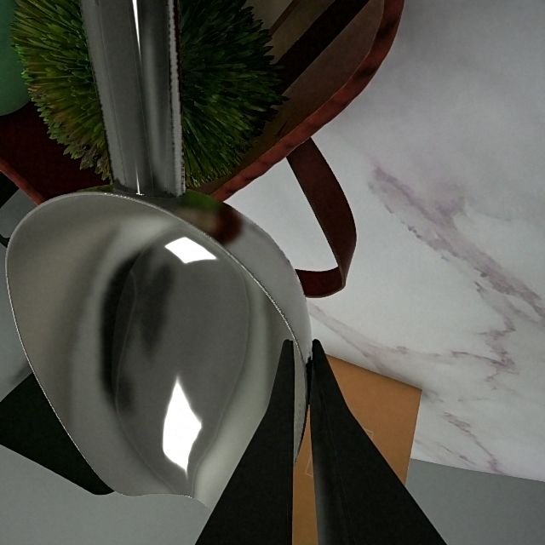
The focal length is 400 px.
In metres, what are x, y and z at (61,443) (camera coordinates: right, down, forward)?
(-0.581, 0.471, 1.112)

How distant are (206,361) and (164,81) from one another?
0.404 feet

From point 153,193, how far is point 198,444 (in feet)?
0.47

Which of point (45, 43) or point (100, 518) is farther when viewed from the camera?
point (100, 518)

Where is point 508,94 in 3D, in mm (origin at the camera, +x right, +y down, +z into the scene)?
(158, -119, 270)

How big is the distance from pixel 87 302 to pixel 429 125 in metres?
0.27

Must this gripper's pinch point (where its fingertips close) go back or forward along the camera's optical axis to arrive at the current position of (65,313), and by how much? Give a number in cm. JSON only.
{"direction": "forward", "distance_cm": 2.1}

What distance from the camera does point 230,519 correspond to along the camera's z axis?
3.15 inches

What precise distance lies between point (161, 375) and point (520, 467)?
0.68 m

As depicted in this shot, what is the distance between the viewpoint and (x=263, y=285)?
0.09 meters

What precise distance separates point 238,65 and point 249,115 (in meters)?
0.02

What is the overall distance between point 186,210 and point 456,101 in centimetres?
26.7

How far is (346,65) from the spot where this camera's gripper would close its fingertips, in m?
0.11

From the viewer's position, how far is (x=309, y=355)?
11.0 centimetres

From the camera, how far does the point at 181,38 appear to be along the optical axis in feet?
0.54

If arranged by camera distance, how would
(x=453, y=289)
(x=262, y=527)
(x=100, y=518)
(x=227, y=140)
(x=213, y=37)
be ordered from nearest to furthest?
(x=262, y=527)
(x=213, y=37)
(x=227, y=140)
(x=453, y=289)
(x=100, y=518)

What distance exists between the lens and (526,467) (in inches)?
24.54

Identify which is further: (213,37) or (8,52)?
(8,52)

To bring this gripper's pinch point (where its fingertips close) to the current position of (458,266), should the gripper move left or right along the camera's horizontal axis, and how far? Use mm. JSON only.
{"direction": "right", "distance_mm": 171}

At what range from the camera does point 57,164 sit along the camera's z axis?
0.927 ft

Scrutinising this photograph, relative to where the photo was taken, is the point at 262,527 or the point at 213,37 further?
the point at 213,37

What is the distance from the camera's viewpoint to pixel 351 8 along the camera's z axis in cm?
26.6

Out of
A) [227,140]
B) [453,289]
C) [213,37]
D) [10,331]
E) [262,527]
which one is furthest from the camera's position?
[10,331]

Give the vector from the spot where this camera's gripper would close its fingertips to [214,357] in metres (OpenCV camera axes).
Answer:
(-0.035, 0.011, 0.043)

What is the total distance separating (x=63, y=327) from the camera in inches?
6.04

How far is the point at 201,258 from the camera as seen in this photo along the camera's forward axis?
6.35 inches

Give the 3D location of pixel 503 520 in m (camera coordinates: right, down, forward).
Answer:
(0.716, 0.769, 1.250)
